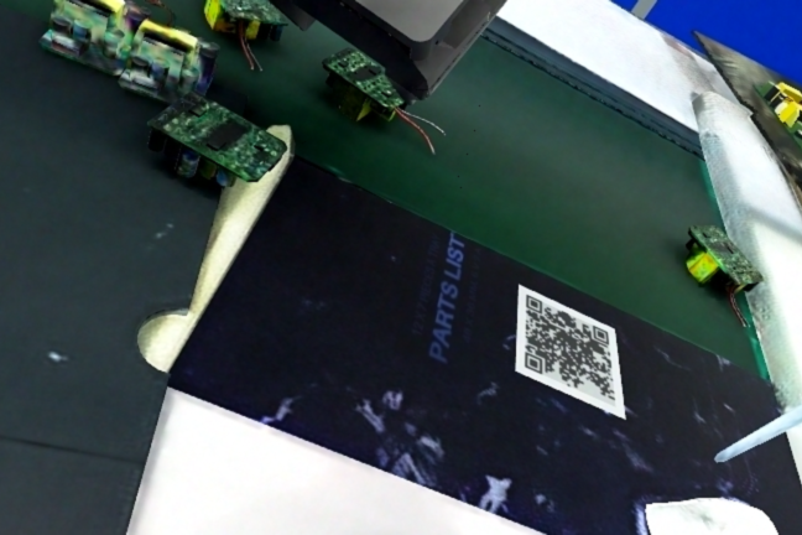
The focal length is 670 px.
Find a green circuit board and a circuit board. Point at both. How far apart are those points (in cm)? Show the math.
Green circuit board: pixel (224, 147), depth: about 27.4 cm
Circuit board: pixel (151, 60), depth: about 30.9 cm
Difference in the image plane: about 6.4 cm
Depth difference = 30.9 - 27.4 = 3.5 cm
Distance = sqrt(difference in the image plane^2 + depth difference^2) = sqrt(6.4^2 + 3.5^2) = 7.3 cm
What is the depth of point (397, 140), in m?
0.39
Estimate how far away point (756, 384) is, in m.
0.37
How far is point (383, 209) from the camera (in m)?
0.33
